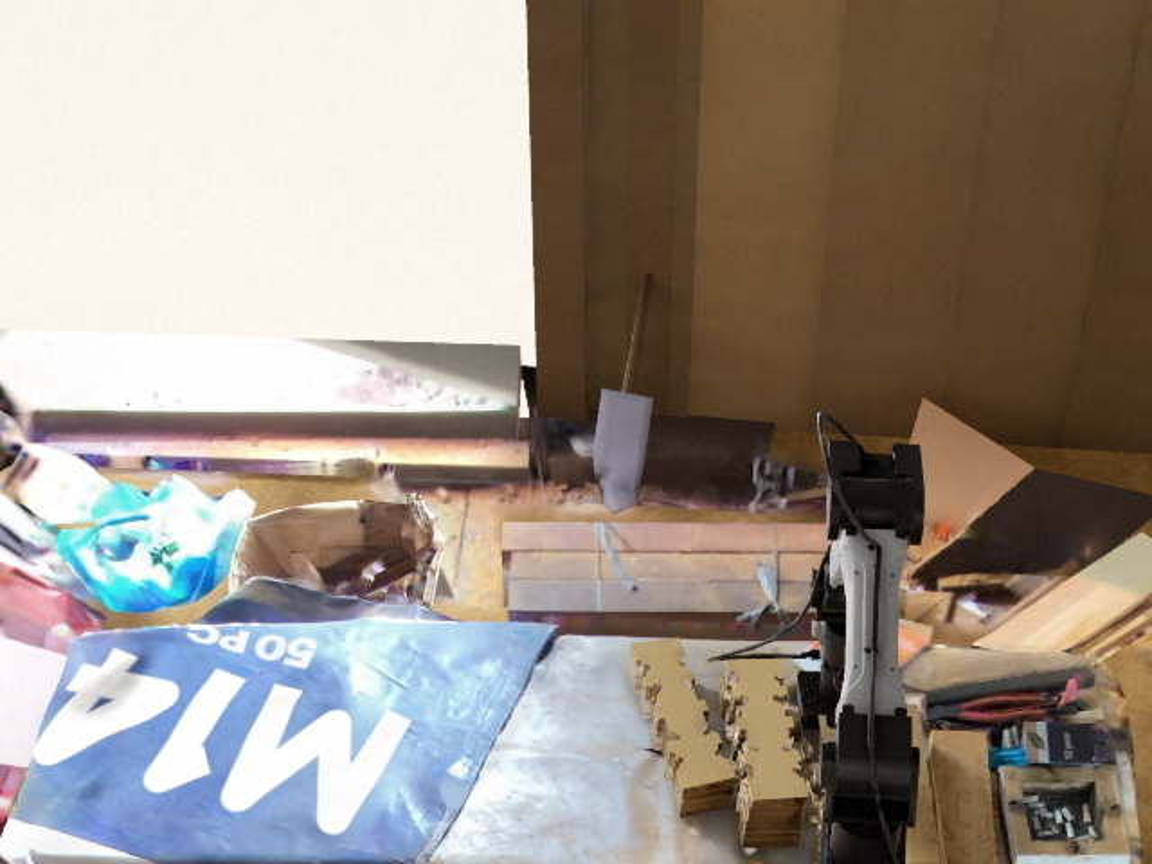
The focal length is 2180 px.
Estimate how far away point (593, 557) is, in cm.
309.1
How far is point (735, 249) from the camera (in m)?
3.209
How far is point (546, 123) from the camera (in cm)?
306.3
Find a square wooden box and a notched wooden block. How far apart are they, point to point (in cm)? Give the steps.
Square wooden box: at (1053, 785), depth ~ 256.4 cm
Notched wooden block: at (778, 773), depth ~ 250.5 cm
Gap in the image plane ~ 33.1 cm
Depth gap = 256.4 - 250.5 = 5.9 cm
Total distance = sqrt(gap in the image plane**2 + depth gap**2) = sqrt(33.1**2 + 5.9**2) = 33.6 cm
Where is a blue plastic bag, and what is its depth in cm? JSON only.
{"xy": [170, 562], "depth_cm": 296.6}
